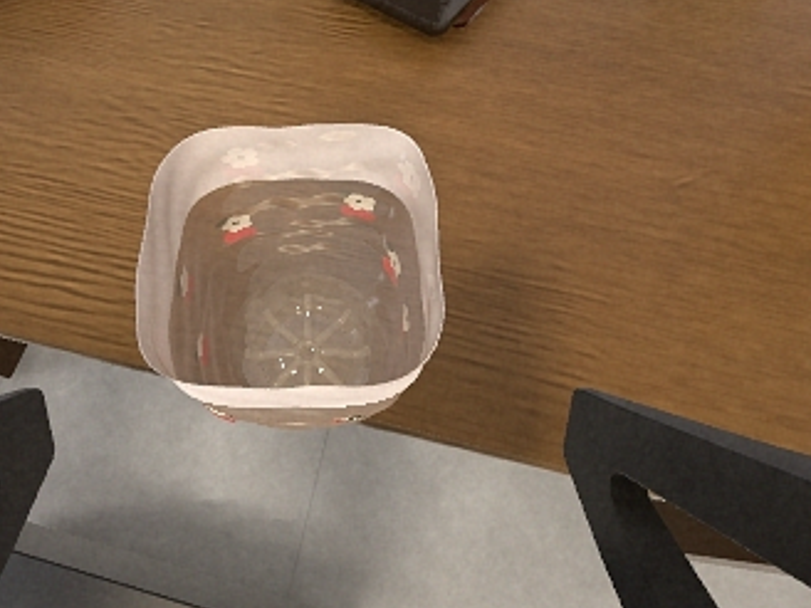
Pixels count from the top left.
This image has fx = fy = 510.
Input: whats the distance gripper tips -> the clear plastic cup at (322, 223)
A: 3.4 inches B: 2.3 inches C: 7.1 inches D: 4.9 inches
Output: A
